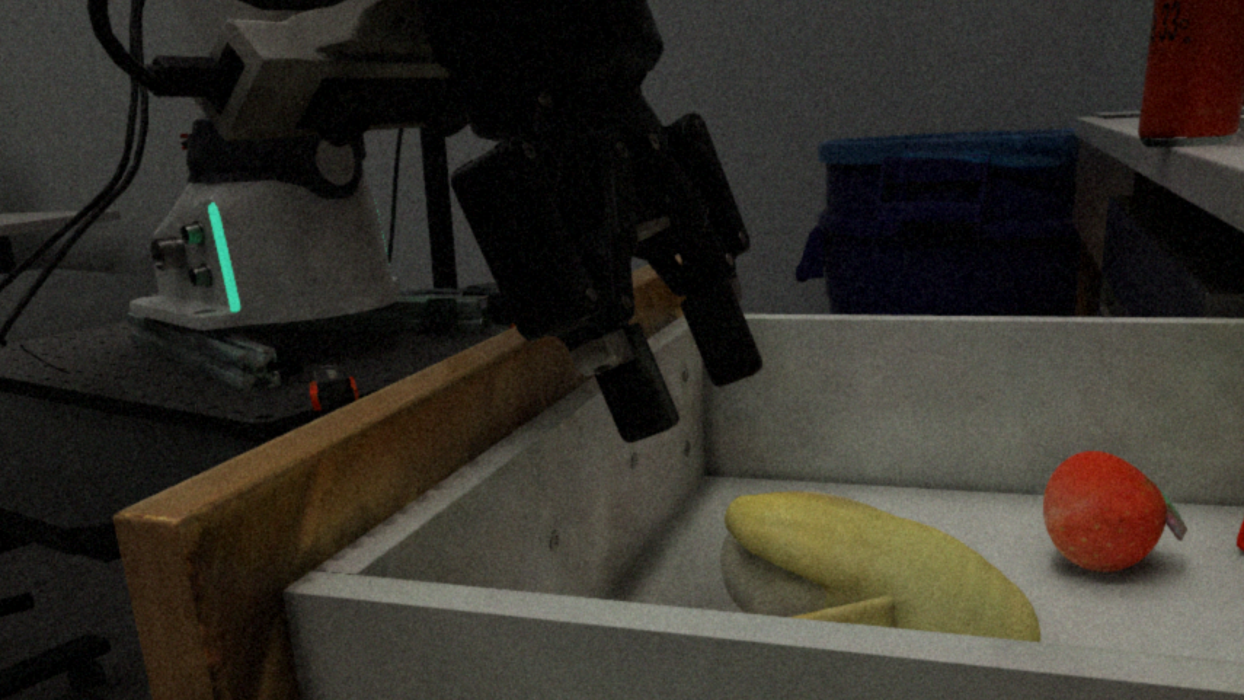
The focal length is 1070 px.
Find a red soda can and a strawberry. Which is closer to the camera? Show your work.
Red soda can: at (1180, 70), depth ≈ 74.2 cm
Strawberry: at (1107, 492), depth ≈ 44.9 cm
Comparison: 44.9 < 74.2
Closer: strawberry
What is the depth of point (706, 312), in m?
0.425
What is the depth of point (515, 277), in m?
0.337
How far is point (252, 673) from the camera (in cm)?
25.7
